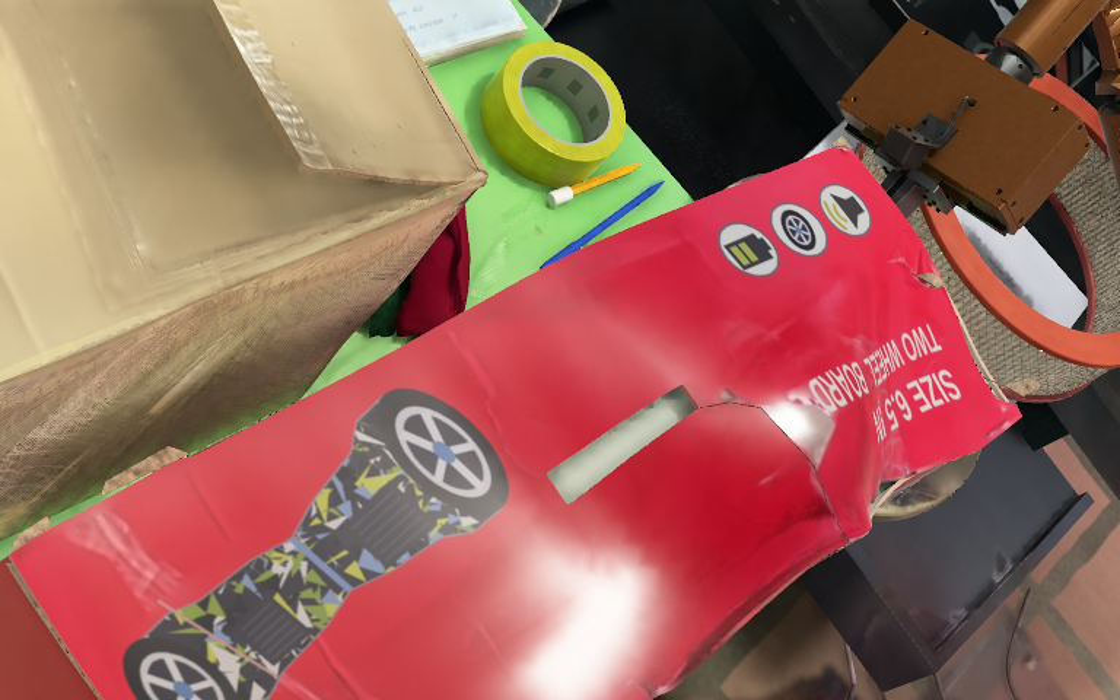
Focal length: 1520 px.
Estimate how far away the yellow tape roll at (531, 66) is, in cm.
116.8
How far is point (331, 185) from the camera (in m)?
0.74
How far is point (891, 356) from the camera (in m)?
0.95
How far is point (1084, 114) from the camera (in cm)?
131.8
